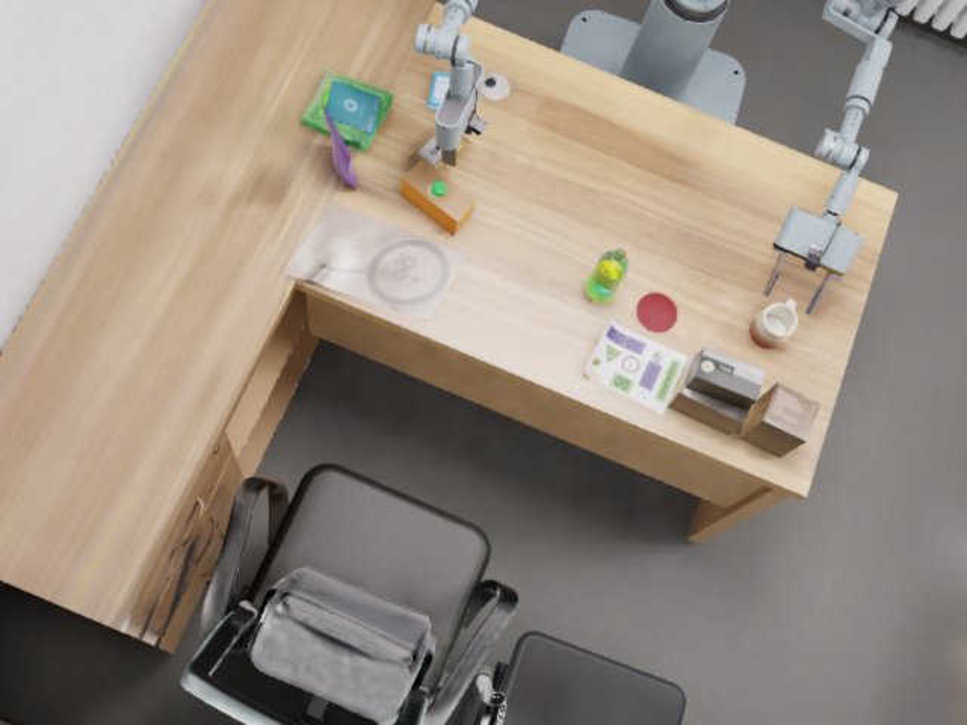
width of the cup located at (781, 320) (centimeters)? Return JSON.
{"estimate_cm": 8}
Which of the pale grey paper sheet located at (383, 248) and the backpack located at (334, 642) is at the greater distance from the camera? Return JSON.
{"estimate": "pale grey paper sheet"}
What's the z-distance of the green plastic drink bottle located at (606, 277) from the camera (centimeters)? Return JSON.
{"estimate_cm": 232}
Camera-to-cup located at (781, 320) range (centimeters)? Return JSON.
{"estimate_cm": 247}
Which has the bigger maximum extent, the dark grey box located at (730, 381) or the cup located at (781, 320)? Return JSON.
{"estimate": "dark grey box"}
